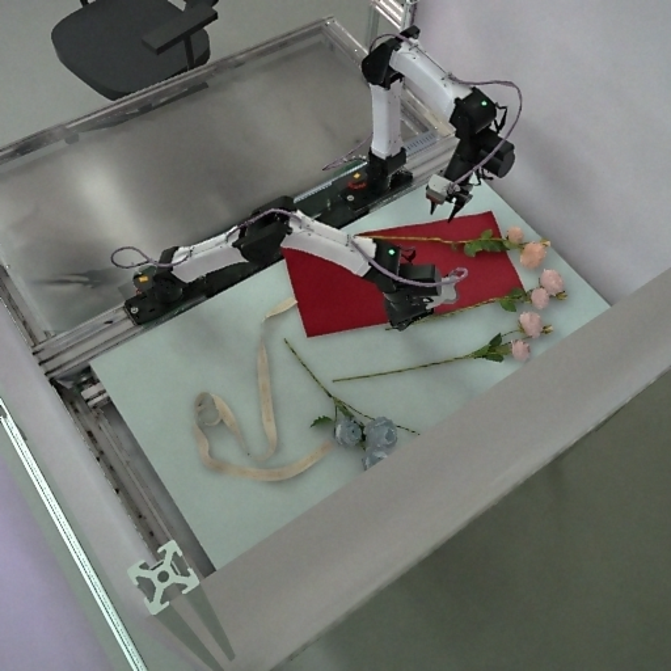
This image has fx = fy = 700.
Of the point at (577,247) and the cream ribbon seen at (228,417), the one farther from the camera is the point at (577,247).
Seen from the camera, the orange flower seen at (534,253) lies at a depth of 1.72 meters.
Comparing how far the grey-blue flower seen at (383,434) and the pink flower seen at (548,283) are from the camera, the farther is the pink flower.
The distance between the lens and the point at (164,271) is 1.49 meters.
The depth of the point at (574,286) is 1.75 meters.
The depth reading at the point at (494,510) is 2.26 meters.
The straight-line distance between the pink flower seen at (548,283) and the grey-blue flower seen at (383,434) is 0.60 meters.
